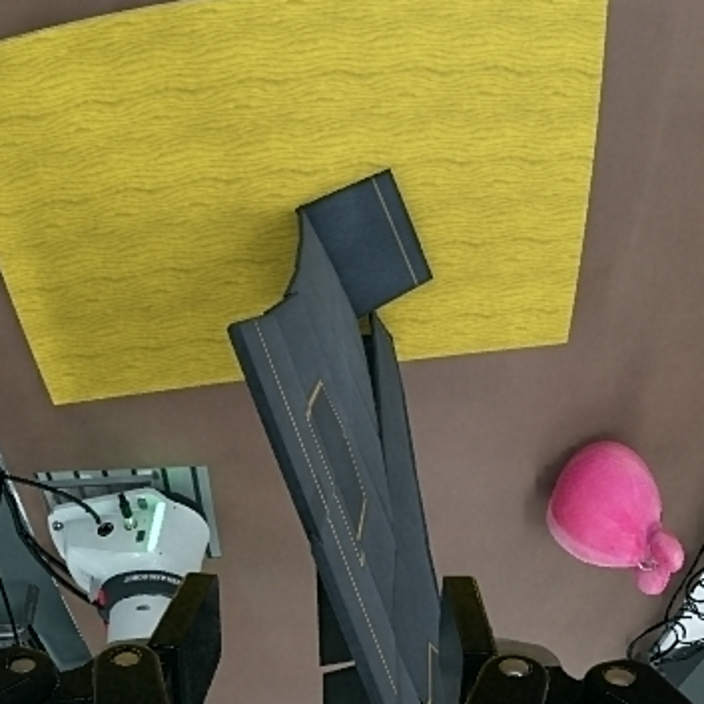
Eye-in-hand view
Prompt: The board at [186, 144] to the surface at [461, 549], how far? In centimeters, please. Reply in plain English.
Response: approx 76.7 cm

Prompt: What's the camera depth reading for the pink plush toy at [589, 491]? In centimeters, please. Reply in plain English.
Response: Looks like 86.3 cm.

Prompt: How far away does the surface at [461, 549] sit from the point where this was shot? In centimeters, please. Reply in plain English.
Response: 104.4 cm, roughly.

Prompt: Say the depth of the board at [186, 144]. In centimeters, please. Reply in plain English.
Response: About 52.5 cm.

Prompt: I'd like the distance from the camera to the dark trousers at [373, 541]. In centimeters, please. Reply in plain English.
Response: Estimated at 31.7 cm.

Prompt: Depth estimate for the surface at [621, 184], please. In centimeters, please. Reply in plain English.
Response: About 69.2 cm.

